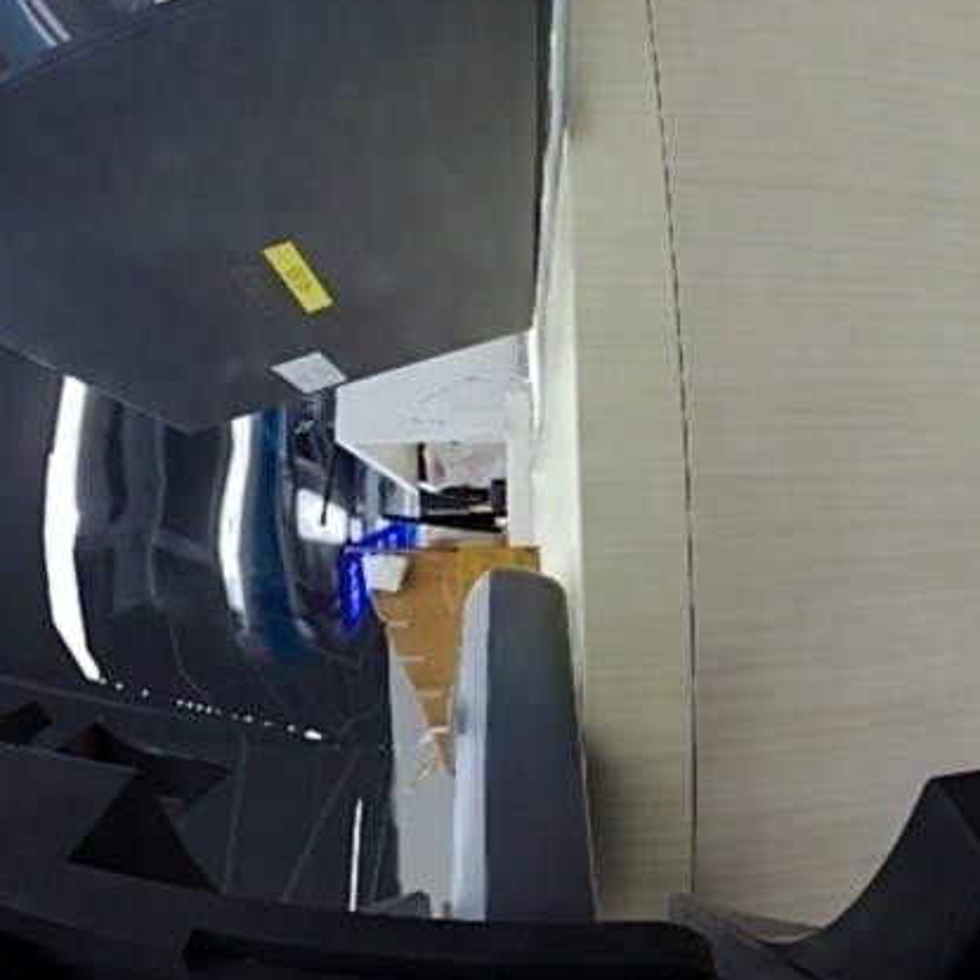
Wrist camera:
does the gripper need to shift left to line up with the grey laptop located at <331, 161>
Yep

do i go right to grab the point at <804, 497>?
Yep

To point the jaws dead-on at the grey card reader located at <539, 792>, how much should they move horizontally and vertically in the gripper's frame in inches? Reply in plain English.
In the wrist camera view, aligning the jaws with the grey card reader located at <539, 792> takes a move of 0.1 in left and 0.9 in up.

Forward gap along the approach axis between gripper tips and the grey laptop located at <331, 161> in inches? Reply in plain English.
For the fingertips to be even with the grey laptop located at <331, 161>, the arm must advance 6.5 in.

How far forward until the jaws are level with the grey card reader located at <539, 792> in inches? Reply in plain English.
Measured along the approach axis, the fingertips are short of the grey card reader located at <539, 792> by 0.5 in.

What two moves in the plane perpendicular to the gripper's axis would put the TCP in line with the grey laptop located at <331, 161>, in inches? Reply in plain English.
The sideways and vertical offset from the gripper's axis to the grey laptop located at <331, 161> is 3.1 in left and 6.1 in up.

